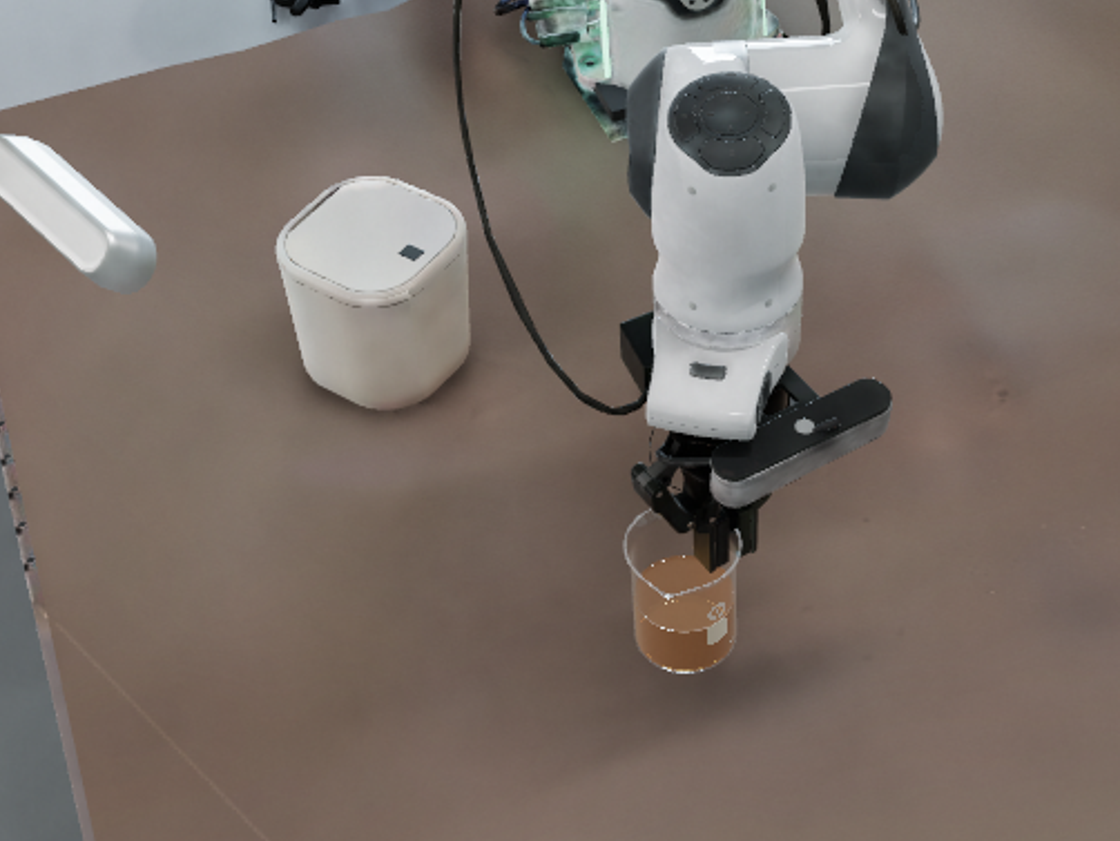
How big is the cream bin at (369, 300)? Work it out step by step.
Actual span ≈ 18.4 cm
Opposite edges: (369, 176), (377, 410)
Span in the image = √((377 - 369)² + (410 - 176)²) = 234 px
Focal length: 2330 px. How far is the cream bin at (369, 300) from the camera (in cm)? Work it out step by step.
Distance = focal length · actual span / span in the image = 2330 · 18.4 / 234 = 183.2 cm
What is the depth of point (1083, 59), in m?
2.024
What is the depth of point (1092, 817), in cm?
149.4
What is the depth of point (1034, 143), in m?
1.955
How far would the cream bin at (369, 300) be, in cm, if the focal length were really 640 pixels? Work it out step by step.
Distance = focal length · actual span / span in the image = 640 · 18.4 / 234 = 50.3 cm
